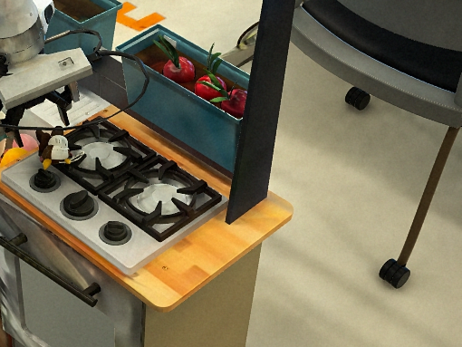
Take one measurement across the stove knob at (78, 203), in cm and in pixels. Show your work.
Real size ≈ 4.6 cm
Edge pixels: (63, 203), (93, 203)
Size in pixels = 93 - 63 = 30 px
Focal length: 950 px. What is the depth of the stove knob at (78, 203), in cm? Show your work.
Depth = focal length * real size / size in pixels = 950 * 4.6 / 30 = 145.7 cm
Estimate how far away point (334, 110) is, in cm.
261.5
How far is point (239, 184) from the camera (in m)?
1.396
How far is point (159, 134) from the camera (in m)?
1.600
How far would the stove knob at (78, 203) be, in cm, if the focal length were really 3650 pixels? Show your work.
Depth = focal length * real size / size in pixels = 3650 * 4.6 / 30 = 559.7 cm
